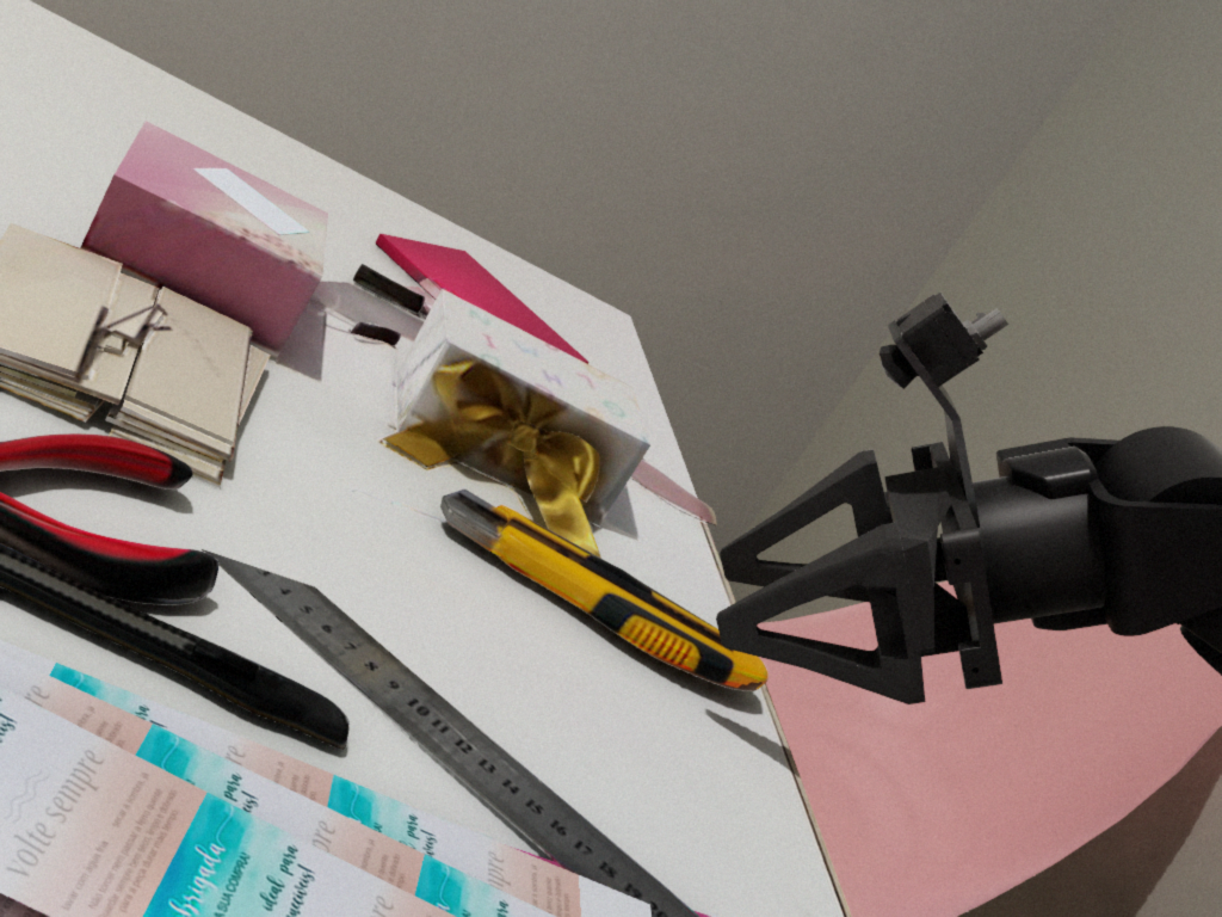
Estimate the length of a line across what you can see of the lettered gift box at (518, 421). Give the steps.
True span ≈ 12.1 cm
Endpoints: (403, 362), (628, 478)
Apparent span = sqrt((628 - 403)^2 + (478 - 362)^2) = 253 px
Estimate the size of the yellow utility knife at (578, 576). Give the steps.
True span ≈ 15.2 cm
Endpoints: (446, 495), (758, 688)
Apparent span = sqrt((758 - 446)^2 + (688 - 495)^2) = 367 px
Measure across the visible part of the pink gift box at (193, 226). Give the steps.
True span ≈ 9.1 cm
Endpoints: (111, 180), (312, 293)
Apparent span = sqrt((312 - 111)^2 + (293 - 180)^2) = 231 px
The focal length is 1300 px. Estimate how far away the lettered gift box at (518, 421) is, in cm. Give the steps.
Depth = focal length * true span / apparent span = 1300 * 12.1 / 253 = 62.2 cm
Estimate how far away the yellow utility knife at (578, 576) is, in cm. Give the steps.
Depth = focal length * true span / apparent span = 1300 * 15.2 / 367 = 53.8 cm
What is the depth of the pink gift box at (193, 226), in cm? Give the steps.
Depth = focal length * true span / apparent span = 1300 * 9.1 / 231 = 51.2 cm
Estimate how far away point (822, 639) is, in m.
1.434
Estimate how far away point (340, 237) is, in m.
0.756
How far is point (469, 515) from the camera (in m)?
0.530
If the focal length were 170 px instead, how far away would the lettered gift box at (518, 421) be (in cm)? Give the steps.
Depth = focal length * true span / apparent span = 170 * 12.1 / 253 = 8.1 cm
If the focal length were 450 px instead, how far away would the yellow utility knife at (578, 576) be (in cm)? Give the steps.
Depth = focal length * true span / apparent span = 450 * 15.2 / 367 = 18.6 cm
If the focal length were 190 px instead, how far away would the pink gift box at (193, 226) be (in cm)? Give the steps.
Depth = focal length * true span / apparent span = 190 * 9.1 / 231 = 7.5 cm
